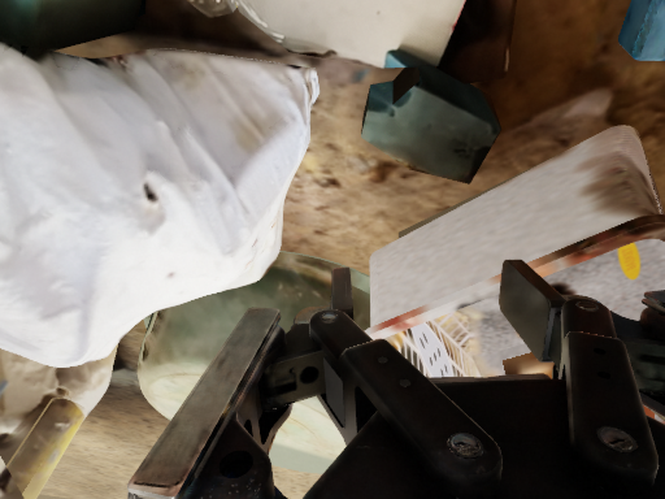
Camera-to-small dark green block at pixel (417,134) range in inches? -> 17.3 in
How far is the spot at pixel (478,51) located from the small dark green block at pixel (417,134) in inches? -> 3.9 in
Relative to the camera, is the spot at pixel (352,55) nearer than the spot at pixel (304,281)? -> Yes
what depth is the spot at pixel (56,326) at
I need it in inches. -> 14.1 in
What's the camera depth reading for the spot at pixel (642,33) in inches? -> 14.6 in
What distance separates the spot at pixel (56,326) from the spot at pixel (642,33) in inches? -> 22.4 in
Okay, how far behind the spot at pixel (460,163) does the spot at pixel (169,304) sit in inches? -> 3.5 in
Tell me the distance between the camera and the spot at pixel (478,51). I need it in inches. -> 16.5 in
